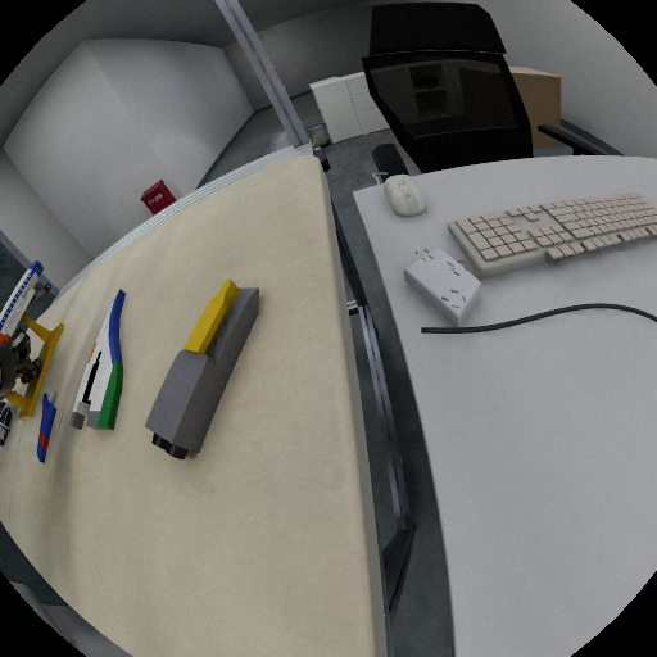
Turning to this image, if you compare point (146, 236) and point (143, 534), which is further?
point (146, 236)

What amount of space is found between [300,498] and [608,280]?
1.426ft

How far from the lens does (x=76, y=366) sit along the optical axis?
0.919 feet

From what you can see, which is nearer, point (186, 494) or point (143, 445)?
point (186, 494)

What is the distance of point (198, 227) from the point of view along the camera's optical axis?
34.8cm

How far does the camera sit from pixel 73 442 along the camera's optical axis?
0.200 m

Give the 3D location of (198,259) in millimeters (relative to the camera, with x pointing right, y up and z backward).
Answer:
(-148, 78, -290)

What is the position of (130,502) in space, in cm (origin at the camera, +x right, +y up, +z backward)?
(-14.8, -13.0, -14.5)

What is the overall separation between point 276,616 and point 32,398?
1.708ft

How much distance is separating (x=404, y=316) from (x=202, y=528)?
11.23 inches

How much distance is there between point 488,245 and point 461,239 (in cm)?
4.1

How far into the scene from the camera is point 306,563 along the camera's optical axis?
10.2cm

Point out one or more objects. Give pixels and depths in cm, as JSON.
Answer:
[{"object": "yellow stand", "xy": [31, 402], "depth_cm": 27.4}, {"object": "mouse", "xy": [407, 198], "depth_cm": 40.5}, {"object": "wing", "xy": [108, 358], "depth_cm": 23.1}, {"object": "fuselage", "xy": [19, 306], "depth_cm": 29.6}, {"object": "power strip", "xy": [435, 279], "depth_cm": 29.8}, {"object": "engine", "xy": [211, 365], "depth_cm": 16.4}]

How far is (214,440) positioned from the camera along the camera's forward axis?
156 millimetres

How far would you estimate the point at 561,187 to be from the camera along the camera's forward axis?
355 mm

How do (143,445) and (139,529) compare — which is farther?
(143,445)

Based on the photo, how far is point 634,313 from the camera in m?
0.203

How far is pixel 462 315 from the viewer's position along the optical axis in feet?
0.896
